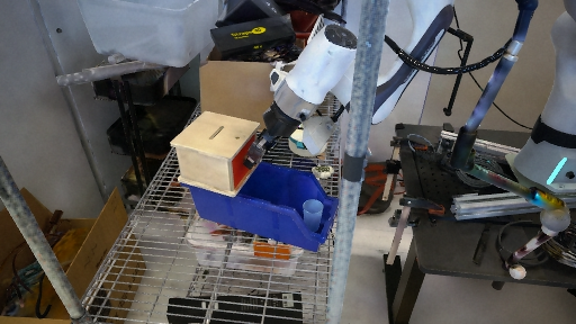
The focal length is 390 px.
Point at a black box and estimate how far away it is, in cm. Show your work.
Location: (266, 36)
Endpoints: (214, 44), (290, 27)
Size in the image = sqrt((290 - 214)^2 + (44 - 27)^2) = 78 px
Actual size: about 27.0 cm
Depth = focal length * actual size / size in the image = 390 * 27.0 / 78 = 135.0 cm
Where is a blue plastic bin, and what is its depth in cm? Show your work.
Location: (253, 206)
Endpoints: (248, 232), (268, 163)
Size in the image = sqrt((268 - 248)^2 + (232 - 163)^2) = 72 px
Actual size: about 17.7 cm
Depth = focal length * actual size / size in the image = 390 * 17.7 / 72 = 95.9 cm
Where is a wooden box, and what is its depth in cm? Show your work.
Location: (198, 144)
Endpoints: (207, 190), (224, 114)
Size in the image = sqrt((224 - 207)^2 + (190 - 114)^2) = 78 px
Actual size: about 18.4 cm
Depth = focal length * actual size / size in the image = 390 * 18.4 / 78 = 92.0 cm
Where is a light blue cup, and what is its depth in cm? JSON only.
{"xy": [309, 210], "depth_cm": 97.7}
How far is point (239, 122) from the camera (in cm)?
92.1
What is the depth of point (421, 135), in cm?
126.8
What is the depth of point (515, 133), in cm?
128.3
